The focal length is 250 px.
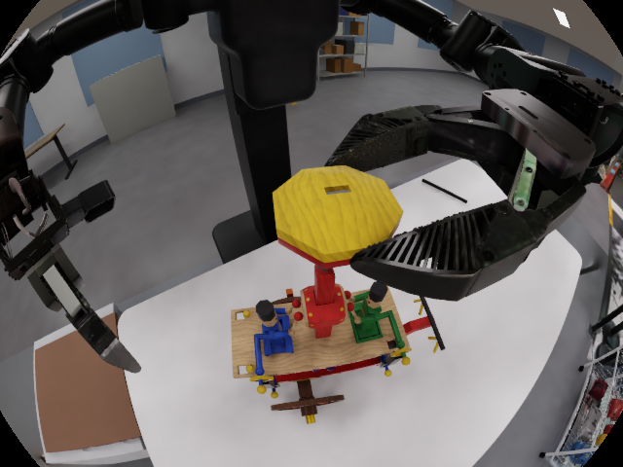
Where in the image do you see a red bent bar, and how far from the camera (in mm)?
[428, 319], 316 mm

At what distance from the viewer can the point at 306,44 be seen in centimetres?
40.8

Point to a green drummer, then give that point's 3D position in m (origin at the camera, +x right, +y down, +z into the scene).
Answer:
(370,316), at (0.054, 0.076, 0.213)

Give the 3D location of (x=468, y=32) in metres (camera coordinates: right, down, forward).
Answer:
(0.279, -0.357, 0.270)

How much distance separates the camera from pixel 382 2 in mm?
354

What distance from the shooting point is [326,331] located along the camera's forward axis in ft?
0.759

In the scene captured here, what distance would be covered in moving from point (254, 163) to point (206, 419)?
71.2 centimetres

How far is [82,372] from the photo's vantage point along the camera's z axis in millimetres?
531

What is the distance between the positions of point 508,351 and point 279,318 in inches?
17.68

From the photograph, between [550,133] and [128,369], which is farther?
[128,369]

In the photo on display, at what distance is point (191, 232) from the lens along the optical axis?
1616 mm

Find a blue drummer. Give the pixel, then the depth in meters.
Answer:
(276, 340), 0.229 meters

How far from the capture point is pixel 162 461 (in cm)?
22.4

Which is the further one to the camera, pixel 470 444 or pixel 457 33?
pixel 457 33

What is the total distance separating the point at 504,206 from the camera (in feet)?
0.270

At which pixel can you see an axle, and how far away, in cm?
(305, 396), 27.8 cm

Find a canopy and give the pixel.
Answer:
(347,218)

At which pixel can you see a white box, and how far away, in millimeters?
[138, 450], 414 millimeters

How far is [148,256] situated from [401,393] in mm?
1733

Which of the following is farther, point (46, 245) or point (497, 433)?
point (497, 433)

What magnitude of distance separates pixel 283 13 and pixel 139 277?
165.9 cm

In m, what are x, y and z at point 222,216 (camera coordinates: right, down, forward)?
(-0.646, -0.124, 1.710)

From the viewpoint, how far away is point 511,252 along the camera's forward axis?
0.071 metres
